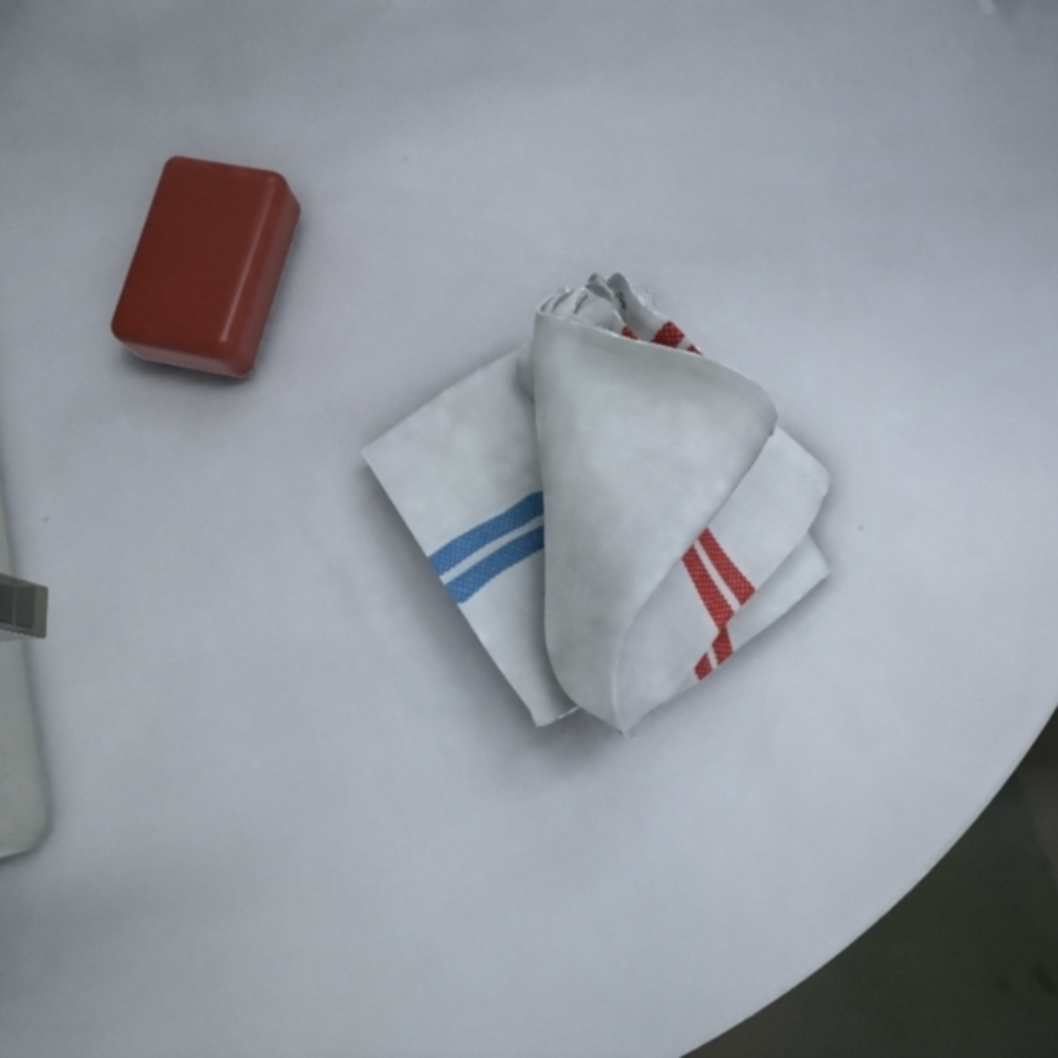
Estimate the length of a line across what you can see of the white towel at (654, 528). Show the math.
Real span ≈ 16.1 cm
Opposite edges: (516, 361), (747, 641)
Span in pixels = √((747 − 516)² + (641 − 361)²) = 363 px
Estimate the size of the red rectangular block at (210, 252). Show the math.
Real span ≈ 10.1 cm
Opposite edges: (176, 364), (237, 165)
Span in pixels = √((237 − 176)² + (364 − 165)²) = 208 px
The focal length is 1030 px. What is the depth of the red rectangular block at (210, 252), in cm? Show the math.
Distance from the camera = focal length × real span ÷ span in pixels = 1030 × 10.1 ÷ 208 = 50.0 cm
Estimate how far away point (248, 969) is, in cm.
44.7
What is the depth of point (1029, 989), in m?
1.08
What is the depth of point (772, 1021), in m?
1.09
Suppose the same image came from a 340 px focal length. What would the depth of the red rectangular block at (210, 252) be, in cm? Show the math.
Distance from the camera = focal length × real span ÷ span in pixels = 340 × 10.1 ÷ 208 = 16.5 cm
